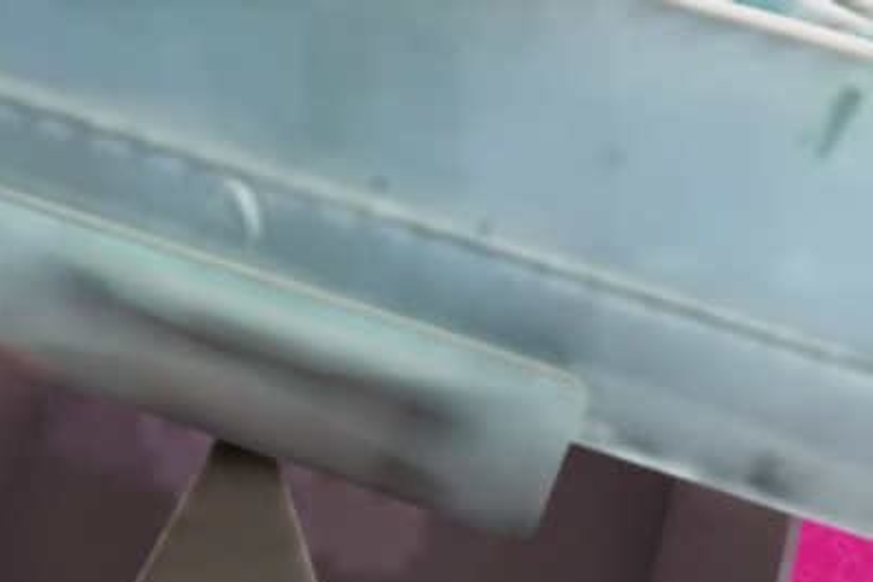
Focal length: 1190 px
The left/right gap between the gripper fingers and the spot at pixel [435, 20] measures 1.6 centimetres right.
The approach depth from the fingertips to the spot at pixel [435, 20] is about 1.1 centimetres.
To line the gripper up with the spot at pixel [420, 23], it needs to move 1.5 centimetres right.
